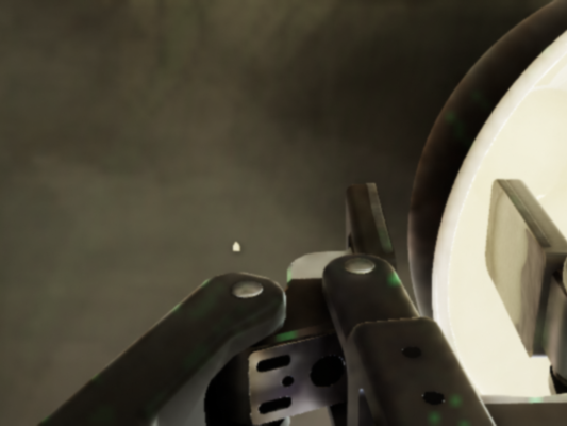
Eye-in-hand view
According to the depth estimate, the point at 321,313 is 12.2cm from the camera.
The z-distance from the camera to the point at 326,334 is 11.8cm.
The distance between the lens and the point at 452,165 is 14.5cm.
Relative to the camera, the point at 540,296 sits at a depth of 13.3cm.
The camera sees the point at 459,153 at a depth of 14.4cm.
